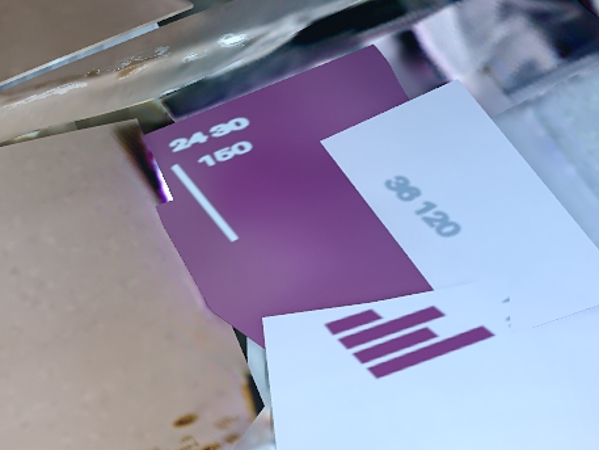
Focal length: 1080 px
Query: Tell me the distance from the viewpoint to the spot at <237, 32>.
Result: 99.7 centimetres.
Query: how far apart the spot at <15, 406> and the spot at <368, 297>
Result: 29.2 centimetres.
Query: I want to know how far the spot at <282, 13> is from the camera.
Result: 101.6 centimetres.
